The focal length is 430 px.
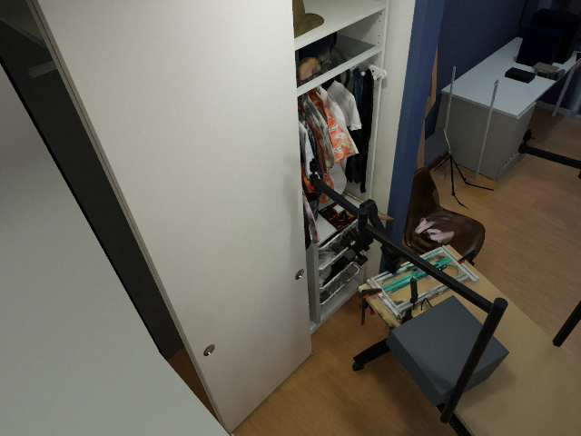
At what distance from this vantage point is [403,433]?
2.517 metres

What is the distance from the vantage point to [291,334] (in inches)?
99.84

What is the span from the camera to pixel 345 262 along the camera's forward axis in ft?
9.766

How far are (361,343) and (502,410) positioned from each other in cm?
125.7

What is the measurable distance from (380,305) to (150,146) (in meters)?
1.420

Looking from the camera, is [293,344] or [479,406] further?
[293,344]

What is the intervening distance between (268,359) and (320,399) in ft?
1.681

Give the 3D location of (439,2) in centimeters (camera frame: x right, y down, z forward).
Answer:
(64.1, -92.5, 183.1)

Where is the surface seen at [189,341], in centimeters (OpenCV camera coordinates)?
(-43.3, 53.0, 182.5)

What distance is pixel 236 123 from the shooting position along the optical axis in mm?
1430

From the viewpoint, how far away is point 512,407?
1.756 meters

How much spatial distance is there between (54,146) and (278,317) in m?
1.346

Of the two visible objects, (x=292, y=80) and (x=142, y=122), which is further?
(x=292, y=80)

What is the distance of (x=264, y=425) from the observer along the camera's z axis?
2.598 m

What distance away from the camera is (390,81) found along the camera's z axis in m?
2.103

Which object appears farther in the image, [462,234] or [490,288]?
[462,234]

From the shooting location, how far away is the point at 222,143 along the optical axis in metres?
1.426
